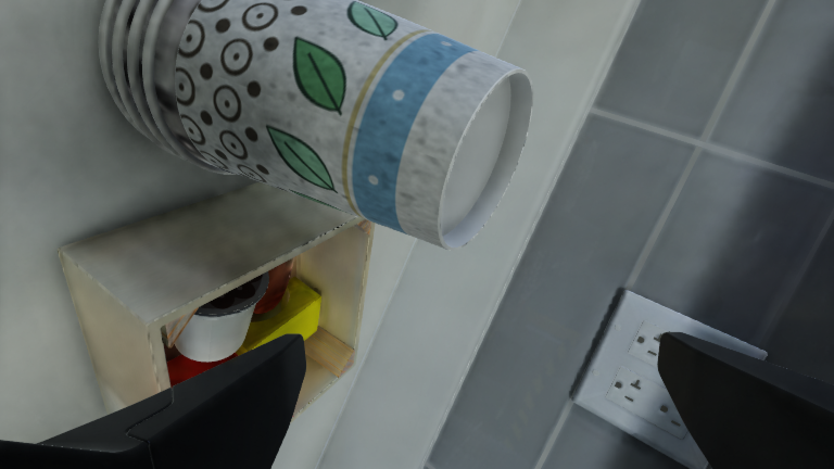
the coffee pod located at [224, 332] sideways distance from gripper ... left by 11.3 cm
required lateral move for the surface at [422, 340] ... left
offset to the surface at [335, 219], gripper frame ... left by 6.5 cm, up by 0.5 cm, forward by 12.6 cm
camera-to-coffee pod located at [224, 332] distance ... 21.3 cm
the surface at [336, 278] left-right offset from the fingertips ... left by 7.7 cm
tool tip to the surface at [336, 278] along axis ... 17.2 cm
